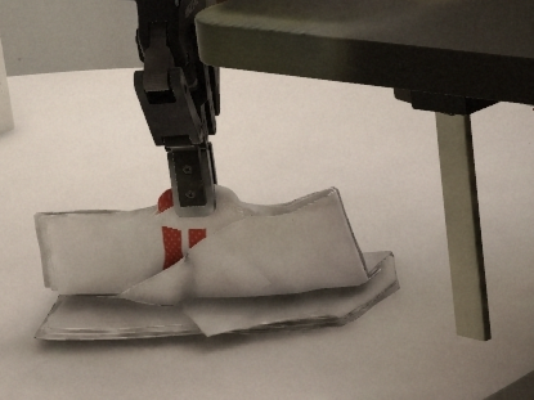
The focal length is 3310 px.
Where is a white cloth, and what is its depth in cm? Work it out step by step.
Pixel: (278, 247)
Opposite edges: (41, 265), (393, 254)
Apparent span = √((393 - 41)² + (265 - 254)²) = 352 px
Physical span ≈ 19.9 cm
Distance from the camera = focal length · physical span / apparent span = 3310 · 19.9 / 352 = 187.1 cm
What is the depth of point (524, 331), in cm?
175.0
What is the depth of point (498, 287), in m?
1.823
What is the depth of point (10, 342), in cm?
184.9
